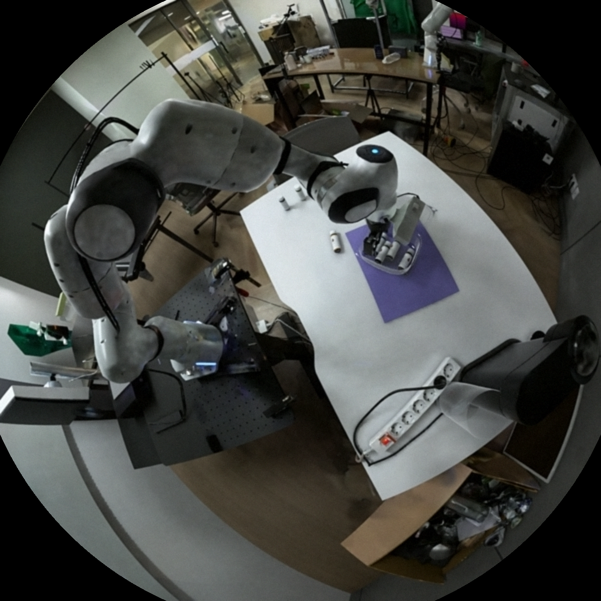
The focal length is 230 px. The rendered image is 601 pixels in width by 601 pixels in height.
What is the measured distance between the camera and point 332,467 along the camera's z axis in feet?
3.812

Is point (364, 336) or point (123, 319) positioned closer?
point (123, 319)

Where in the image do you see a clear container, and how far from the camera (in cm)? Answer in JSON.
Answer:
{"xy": [454, 409], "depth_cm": 36.8}

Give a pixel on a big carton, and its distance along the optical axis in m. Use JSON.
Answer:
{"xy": [426, 524], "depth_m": 0.531}

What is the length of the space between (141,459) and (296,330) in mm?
1177

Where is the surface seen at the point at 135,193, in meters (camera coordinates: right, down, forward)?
(-0.153, -0.100, 0.155)

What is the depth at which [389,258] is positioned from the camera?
640 millimetres

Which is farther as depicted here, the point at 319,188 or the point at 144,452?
the point at 144,452

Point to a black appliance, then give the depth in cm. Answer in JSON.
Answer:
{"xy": [541, 375], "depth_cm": 21.6}

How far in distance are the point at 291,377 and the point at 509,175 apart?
243.1 centimetres

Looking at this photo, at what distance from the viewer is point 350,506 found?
103.4cm

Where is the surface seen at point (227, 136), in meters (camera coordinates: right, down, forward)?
(-0.078, -0.177, 0.192)

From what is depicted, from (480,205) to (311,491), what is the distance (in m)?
2.422

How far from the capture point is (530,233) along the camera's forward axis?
42.10 inches

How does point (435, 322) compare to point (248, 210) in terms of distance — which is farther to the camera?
point (248, 210)

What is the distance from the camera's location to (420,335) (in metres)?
0.575

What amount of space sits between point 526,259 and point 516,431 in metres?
1.187

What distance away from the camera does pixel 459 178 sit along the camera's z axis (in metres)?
1.374

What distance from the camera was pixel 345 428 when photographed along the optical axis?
570mm

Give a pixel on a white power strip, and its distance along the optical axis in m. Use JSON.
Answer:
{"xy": [417, 401], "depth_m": 0.509}

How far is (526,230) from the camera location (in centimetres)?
108.7
